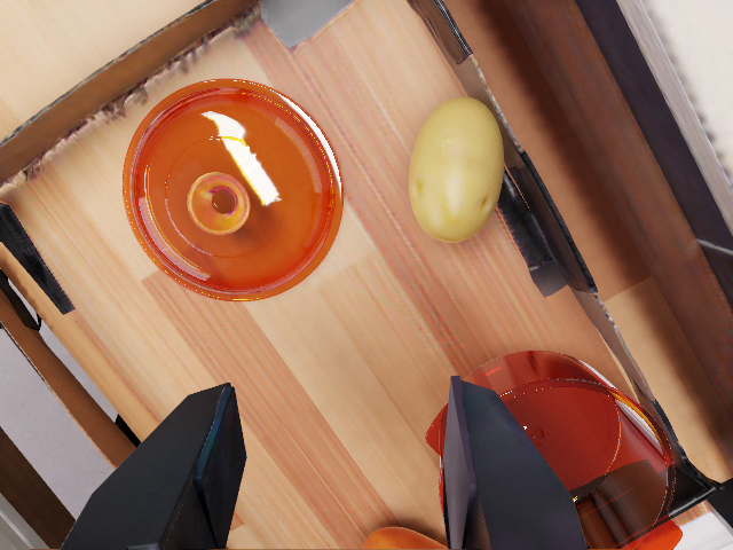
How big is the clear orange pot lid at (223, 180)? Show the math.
Physical span ≈ 8.5 cm
Opposite edges: (152, 109), (313, 270)
Span in pixels = √((313 − 152)² + (270 − 109)²) = 228 px
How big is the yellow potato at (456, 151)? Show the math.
Physical span ≈ 4.9 cm
Opposite edges: (456, 97), (456, 242)
Span in pixels = 242 − 97 = 145 px
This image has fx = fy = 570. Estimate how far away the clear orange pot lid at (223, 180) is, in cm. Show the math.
Distance = focal length × physical span / span in pixels = 570 × 8.5 / 228 = 21.2 cm
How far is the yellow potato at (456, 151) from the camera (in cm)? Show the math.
Distance = focal length × physical span / span in pixels = 570 × 4.9 / 145 = 19.3 cm
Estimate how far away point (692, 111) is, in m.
0.087
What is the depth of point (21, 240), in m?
0.231
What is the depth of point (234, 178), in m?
0.200
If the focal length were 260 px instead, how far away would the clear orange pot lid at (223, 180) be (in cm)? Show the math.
Distance = focal length × physical span / span in pixels = 260 × 8.5 / 228 = 9.7 cm
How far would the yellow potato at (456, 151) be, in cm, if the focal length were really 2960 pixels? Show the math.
Distance = focal length × physical span / span in pixels = 2960 × 4.9 / 145 = 100.0 cm
